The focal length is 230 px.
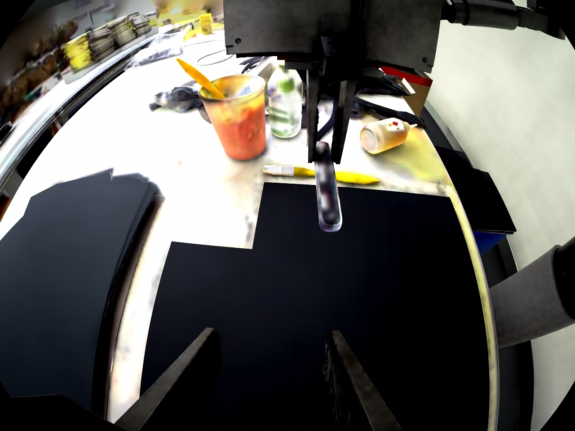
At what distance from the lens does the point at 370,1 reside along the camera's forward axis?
10.3 cm

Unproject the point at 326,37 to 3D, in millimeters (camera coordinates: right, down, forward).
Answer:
(27, -124, 124)

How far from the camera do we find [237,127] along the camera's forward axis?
1.150 ft

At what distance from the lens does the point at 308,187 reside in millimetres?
377

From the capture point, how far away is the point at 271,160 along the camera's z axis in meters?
0.419

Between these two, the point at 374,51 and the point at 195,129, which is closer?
the point at 374,51

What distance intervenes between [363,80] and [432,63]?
53.5 centimetres

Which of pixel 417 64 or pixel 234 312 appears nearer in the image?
pixel 417 64

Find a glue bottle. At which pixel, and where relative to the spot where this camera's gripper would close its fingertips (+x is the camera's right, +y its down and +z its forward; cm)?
(395, 135), offset (22.2, -22.2, 31.0)

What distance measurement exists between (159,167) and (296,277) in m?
0.351

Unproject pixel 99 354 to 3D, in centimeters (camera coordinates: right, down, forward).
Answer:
(-26.2, 19.3, 19.9)

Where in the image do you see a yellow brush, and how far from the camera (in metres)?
(299,170), 0.387 metres

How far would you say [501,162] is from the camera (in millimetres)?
1157

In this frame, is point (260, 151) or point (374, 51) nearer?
point (374, 51)

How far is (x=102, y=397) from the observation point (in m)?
0.167

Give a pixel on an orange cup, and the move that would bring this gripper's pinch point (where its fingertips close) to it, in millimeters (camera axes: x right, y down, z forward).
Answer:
(233, 128), offset (-81, -207, 258)

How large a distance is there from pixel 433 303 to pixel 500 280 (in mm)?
1476

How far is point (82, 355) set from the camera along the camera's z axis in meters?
0.181

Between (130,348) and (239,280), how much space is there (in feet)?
0.615

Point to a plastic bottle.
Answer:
(289,111)

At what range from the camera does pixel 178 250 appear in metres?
0.307

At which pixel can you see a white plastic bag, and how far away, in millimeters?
(159,44), 992 millimeters
